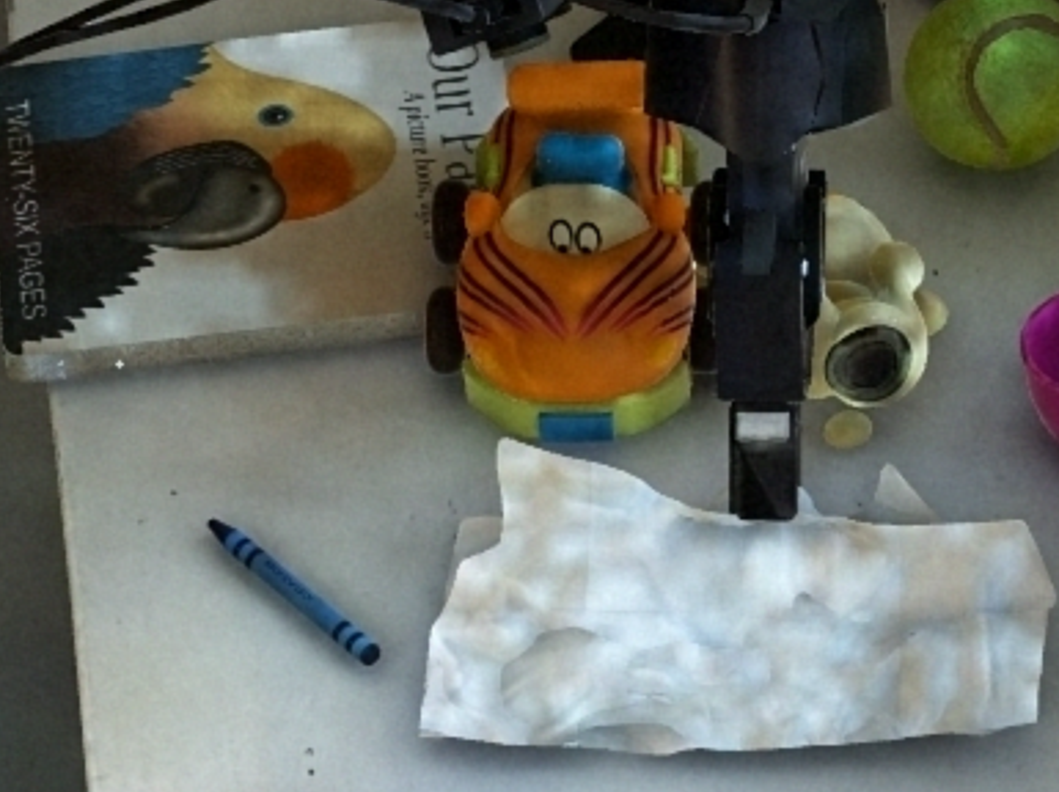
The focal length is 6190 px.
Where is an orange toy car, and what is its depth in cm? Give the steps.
Position in the image: (587, 257)
Edge pixels: (569, 63), (569, 442)
Apparent span = 442 − 63 = 379 px
Actual span ≈ 12.7 cm
Depth = focal length × actual span / apparent span = 6190 × 12.7 / 379 = 207.4 cm
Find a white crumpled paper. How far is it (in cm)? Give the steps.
Position in the image: (799, 636)
Edge pixels: (445, 586), (1044, 629)
Apparent span = √((1044 − 445)² + (629 − 586)²) = 601 px
Actual span ≈ 18.8 cm
Depth = focal length × actual span / apparent span = 6190 × 18.8 / 601 = 193.6 cm
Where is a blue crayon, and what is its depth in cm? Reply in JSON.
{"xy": [306, 600], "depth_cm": 198.1}
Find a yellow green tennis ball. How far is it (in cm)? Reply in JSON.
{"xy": [961, 75], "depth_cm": 207.8}
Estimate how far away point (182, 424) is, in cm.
206.3
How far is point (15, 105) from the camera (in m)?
2.177
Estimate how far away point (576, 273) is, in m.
2.011
